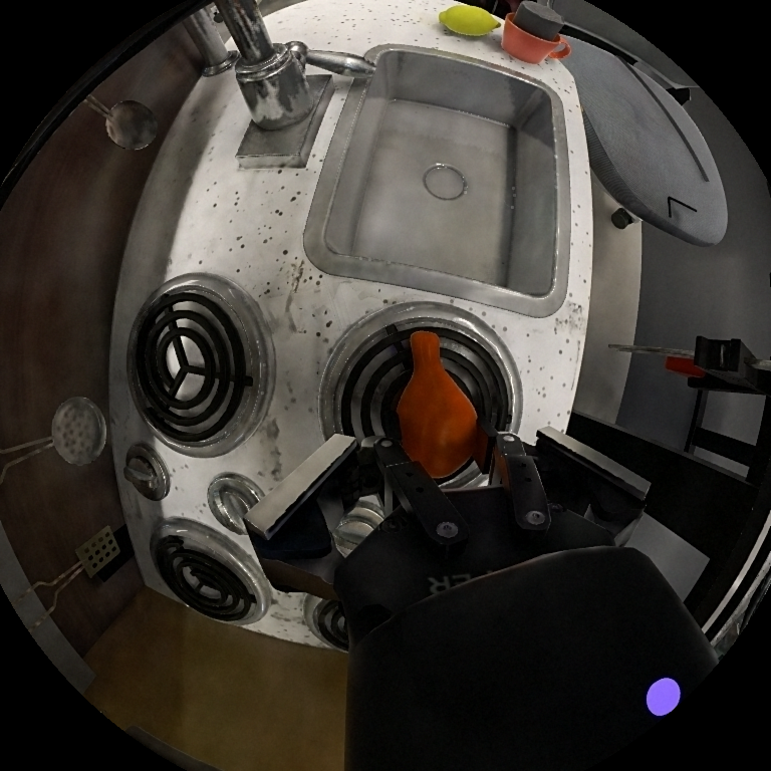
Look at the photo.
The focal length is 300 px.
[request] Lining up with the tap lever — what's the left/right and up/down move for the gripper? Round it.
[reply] Left: 7 cm, up: 25 cm
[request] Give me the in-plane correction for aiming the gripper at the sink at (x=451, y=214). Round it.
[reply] Right: 3 cm, up: 15 cm
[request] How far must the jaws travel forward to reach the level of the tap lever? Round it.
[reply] 3 cm
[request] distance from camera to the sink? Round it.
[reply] 24 cm
